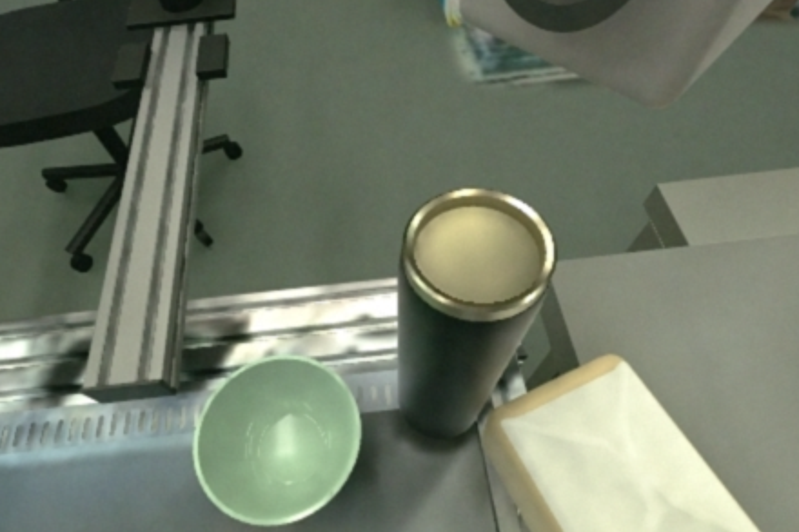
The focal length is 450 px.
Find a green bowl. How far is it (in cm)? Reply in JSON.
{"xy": [293, 413], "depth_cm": 34.9}
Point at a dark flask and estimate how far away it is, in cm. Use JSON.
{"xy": [462, 296], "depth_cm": 17.4}
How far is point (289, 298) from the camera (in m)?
0.408
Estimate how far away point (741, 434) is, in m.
0.324
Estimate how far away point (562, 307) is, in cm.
37.8
